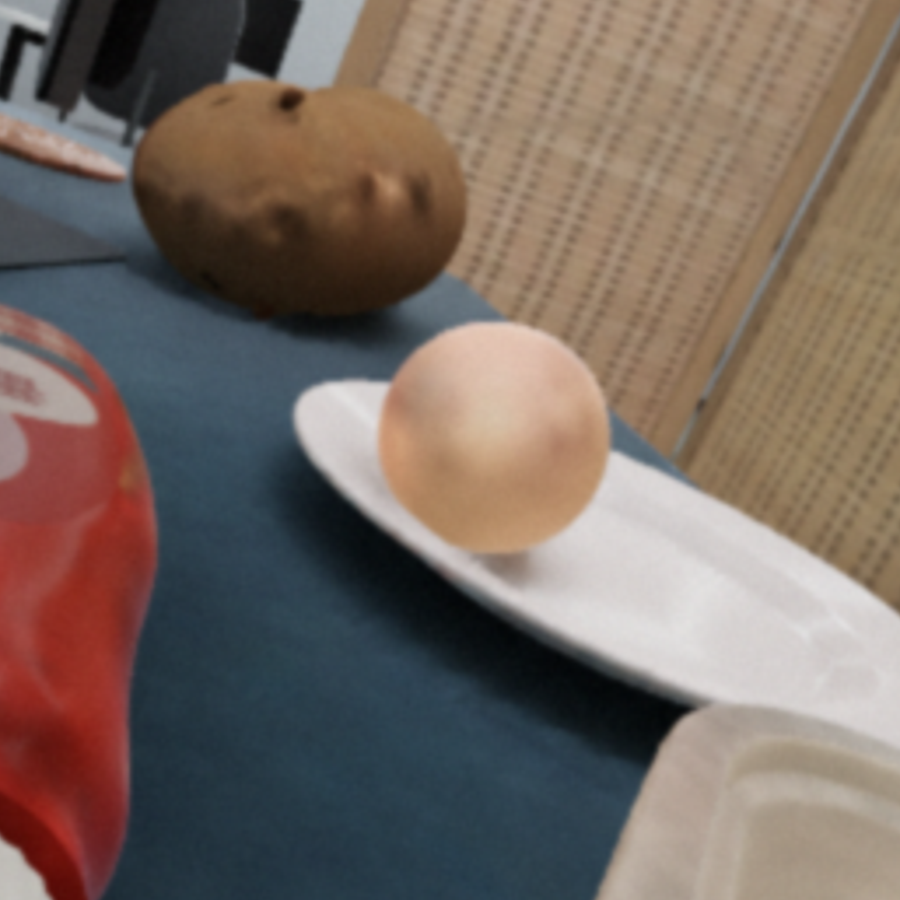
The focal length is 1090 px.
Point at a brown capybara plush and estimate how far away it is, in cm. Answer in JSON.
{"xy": [281, 225], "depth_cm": 46.8}
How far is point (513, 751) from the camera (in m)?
0.212
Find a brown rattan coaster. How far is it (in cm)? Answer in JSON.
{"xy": [40, 155], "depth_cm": 67.8}
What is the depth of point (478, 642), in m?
0.254
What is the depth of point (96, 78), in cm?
18.9
